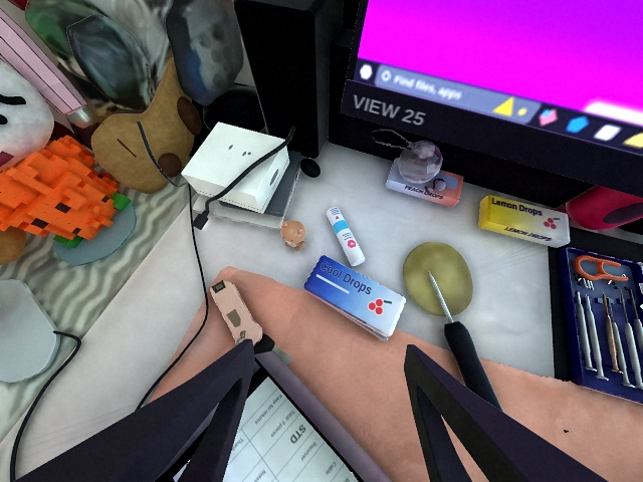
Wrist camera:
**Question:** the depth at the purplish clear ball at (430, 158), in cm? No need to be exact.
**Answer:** 24 centimeters

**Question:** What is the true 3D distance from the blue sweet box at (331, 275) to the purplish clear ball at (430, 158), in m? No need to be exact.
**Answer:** 0.16 meters

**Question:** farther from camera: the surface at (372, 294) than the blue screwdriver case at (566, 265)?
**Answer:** No

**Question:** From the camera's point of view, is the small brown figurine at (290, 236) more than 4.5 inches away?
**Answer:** Yes

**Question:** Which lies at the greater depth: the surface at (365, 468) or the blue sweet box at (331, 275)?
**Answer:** The blue sweet box at (331, 275)

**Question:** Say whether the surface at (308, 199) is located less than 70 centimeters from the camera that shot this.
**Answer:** Yes

